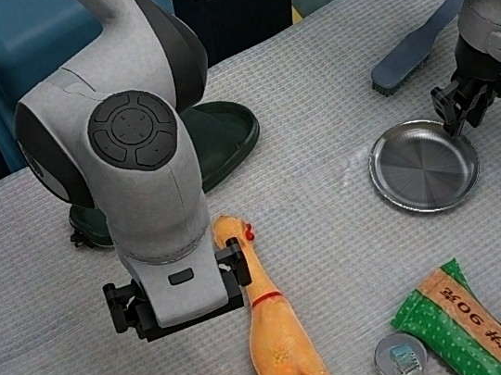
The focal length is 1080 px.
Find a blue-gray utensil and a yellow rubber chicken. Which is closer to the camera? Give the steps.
Blue-gray utensil: at (401, 58), depth ~ 143.2 cm
Yellow rubber chicken: at (277, 328), depth ~ 119.2 cm
Compare the depths: 119.2 < 143.2
Closer to the camera: yellow rubber chicken
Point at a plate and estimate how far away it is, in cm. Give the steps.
Position in the image: (443, 164)
Edges: (368, 165), (480, 165)
Apparent span = 480 - 368 = 112 px
Actual span ~ 13.8 cm
Depth = focal length * actual span / apparent span = 1080 * 13.8 / 112 = 133.1 cm
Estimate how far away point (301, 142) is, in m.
1.414
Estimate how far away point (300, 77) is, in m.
1.471
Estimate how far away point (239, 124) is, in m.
1.421
